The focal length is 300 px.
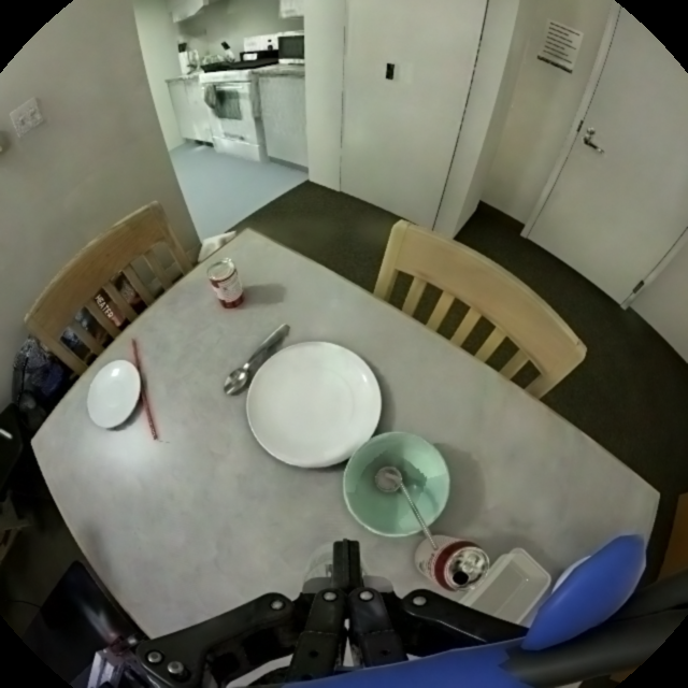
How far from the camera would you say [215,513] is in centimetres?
37.0

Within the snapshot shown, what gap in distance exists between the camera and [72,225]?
2.841 feet

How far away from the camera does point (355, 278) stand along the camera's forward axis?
1598 mm

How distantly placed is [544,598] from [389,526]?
0.327 meters

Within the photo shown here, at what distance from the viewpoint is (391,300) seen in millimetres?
1531

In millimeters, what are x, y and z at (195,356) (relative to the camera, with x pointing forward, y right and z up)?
(501, -270, -22)

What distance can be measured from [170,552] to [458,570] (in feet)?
1.325

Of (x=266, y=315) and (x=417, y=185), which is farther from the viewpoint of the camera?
(x=417, y=185)

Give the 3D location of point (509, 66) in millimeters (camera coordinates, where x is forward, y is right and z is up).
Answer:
(834, 781, 1314)

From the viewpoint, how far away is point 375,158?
1.646 metres

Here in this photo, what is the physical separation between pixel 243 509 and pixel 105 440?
293mm

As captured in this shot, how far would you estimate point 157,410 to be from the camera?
1.461 feet

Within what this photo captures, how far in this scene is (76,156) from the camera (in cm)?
70.5

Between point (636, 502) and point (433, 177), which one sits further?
point (433, 177)

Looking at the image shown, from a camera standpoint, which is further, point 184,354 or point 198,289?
point 198,289

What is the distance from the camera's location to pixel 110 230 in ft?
1.624

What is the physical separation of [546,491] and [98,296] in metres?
1.716
